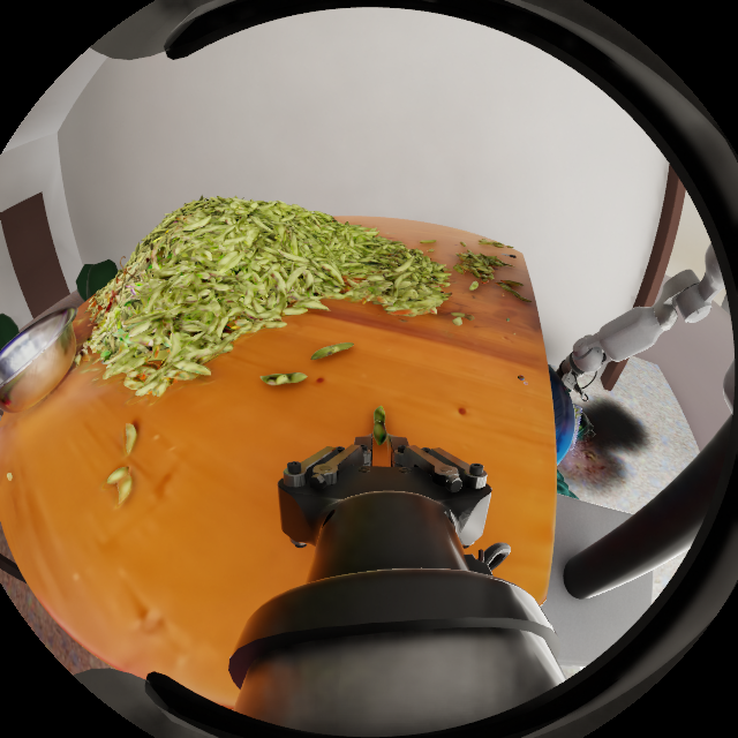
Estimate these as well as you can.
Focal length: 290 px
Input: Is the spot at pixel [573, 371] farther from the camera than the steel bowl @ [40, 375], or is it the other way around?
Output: spot at pixel [573, 371]
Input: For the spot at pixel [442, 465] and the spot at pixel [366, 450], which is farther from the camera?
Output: spot at pixel [366, 450]
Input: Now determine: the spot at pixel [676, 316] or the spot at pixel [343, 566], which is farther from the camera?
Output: spot at pixel [676, 316]
